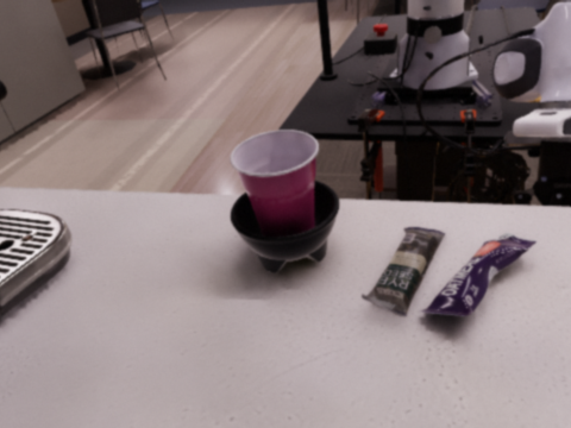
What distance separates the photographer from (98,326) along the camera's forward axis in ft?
1.616

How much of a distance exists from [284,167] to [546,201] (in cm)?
38.8

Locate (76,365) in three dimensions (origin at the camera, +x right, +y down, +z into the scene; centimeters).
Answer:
(-20.2, 14.7, 45.2)

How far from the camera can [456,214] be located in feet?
1.859

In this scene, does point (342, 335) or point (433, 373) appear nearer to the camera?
point (433, 373)

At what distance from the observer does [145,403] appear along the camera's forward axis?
0.406 meters

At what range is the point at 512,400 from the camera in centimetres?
36.2

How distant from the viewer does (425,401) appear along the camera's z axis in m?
0.372

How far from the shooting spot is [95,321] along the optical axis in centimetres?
49.9

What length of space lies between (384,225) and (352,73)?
80.7cm

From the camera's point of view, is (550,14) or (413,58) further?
(413,58)

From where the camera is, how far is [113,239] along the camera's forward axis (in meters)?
0.623

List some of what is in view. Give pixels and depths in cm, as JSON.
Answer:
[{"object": "purple snack bar", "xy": [465, 297], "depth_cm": 41.8}, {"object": "black bowl", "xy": [314, 241], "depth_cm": 48.9}, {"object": "pink plastic cup", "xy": [282, 183], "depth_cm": 45.4}, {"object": "rye seed snack bar", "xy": [416, 246], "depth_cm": 50.1}, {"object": "drip tray grid", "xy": [11, 252], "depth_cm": 54.7}]

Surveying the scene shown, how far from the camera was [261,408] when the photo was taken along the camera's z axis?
0.387m

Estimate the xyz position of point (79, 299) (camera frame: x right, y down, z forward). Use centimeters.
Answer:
(-23.5, 9.7, 53.3)

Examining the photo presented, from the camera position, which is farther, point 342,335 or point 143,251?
point 143,251

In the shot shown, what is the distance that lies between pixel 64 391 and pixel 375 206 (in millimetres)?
403

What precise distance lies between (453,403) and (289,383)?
0.443 feet
